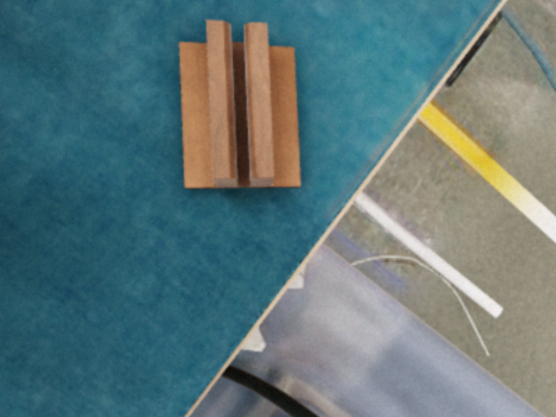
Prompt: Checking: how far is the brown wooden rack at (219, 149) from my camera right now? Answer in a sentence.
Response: The brown wooden rack at (219, 149) sits 319 millimetres from the camera.

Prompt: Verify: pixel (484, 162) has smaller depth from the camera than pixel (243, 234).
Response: nope

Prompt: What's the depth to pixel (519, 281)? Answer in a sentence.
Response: In camera coordinates, pixel (519, 281) has a depth of 1104 millimetres.

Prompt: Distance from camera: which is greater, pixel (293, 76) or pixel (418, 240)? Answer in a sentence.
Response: Of the two, pixel (293, 76) and pixel (418, 240), the farther is pixel (418, 240).

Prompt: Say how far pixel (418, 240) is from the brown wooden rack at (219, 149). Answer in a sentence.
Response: The segment joining pixel (418, 240) and the brown wooden rack at (219, 149) has a length of 841 millimetres.

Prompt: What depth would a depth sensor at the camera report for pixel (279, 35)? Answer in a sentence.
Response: The photo places pixel (279, 35) at a depth of 368 millimetres.

